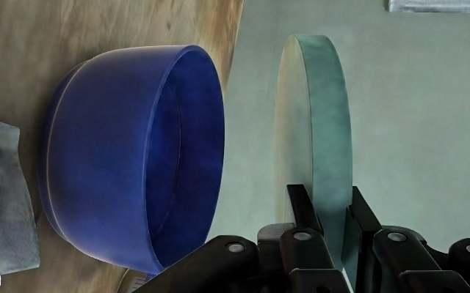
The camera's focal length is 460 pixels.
- From the jaws, how far left or right is the blue cup near [148, 193]?
- 83 millimeters left
- Compute the distance along the gripper's forward axis from the finger tips to the blue cup near [148, 193].
- around 90 millimeters
